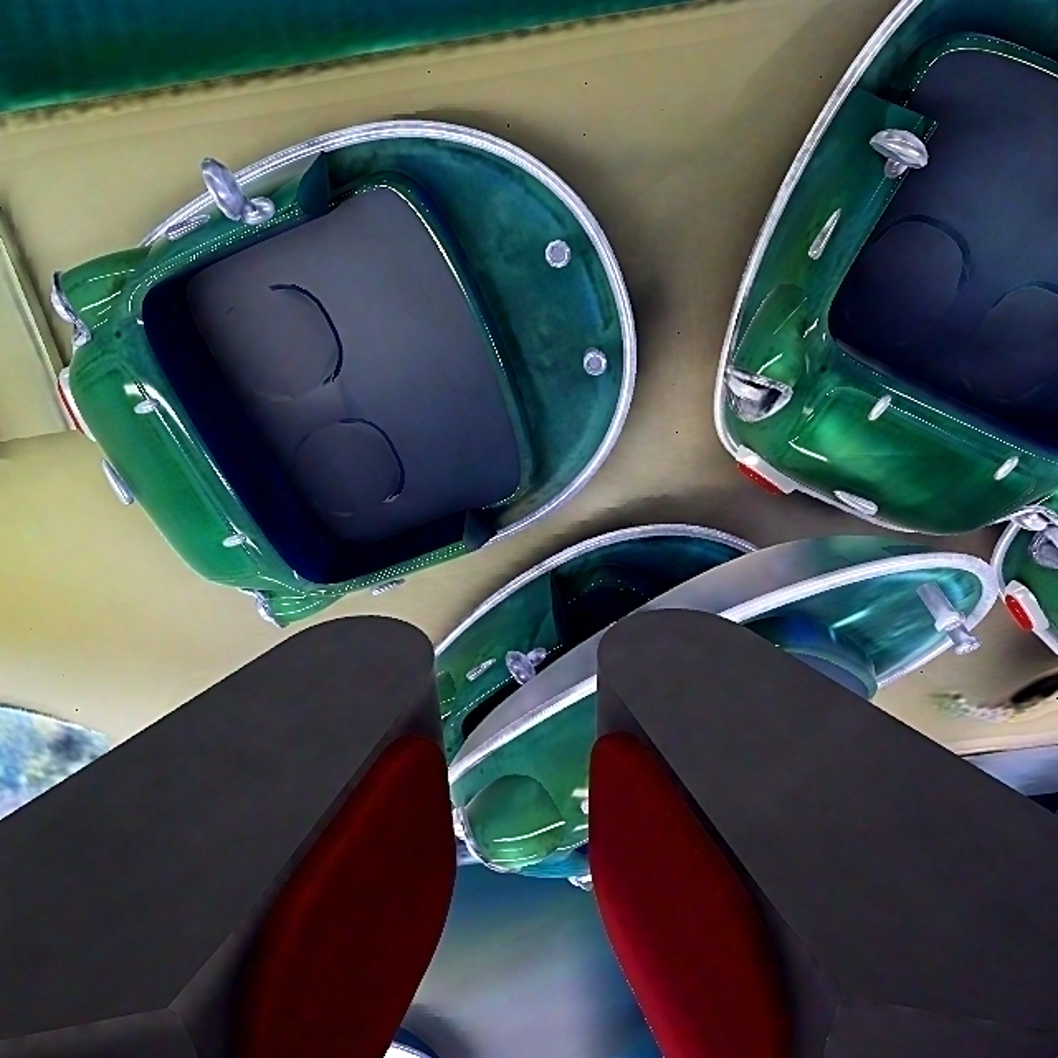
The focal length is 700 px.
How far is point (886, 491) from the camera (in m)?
0.222
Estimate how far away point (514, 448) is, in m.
0.237
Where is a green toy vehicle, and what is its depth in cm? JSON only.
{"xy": [399, 357], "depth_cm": 22.3}
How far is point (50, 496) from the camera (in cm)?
27.9
